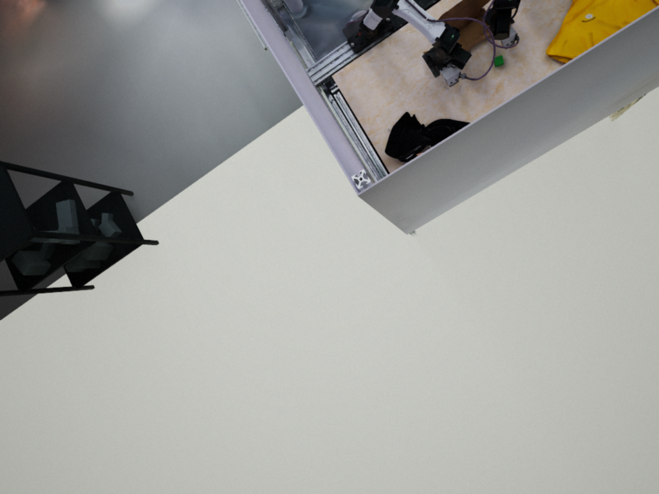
pixel [594, 113] distance from viewpoint ... 1.62 m.
which farther pixel [456, 141] vs pixel [629, 12] ... Pixel [629, 12].
3D distance between pixel [629, 12] and pixel [408, 150] ... 0.91 m.
measured depth of pixel [439, 187] ... 1.34 m.
closer one (pixel [553, 99], pixel [408, 150]) ... Pixel [553, 99].
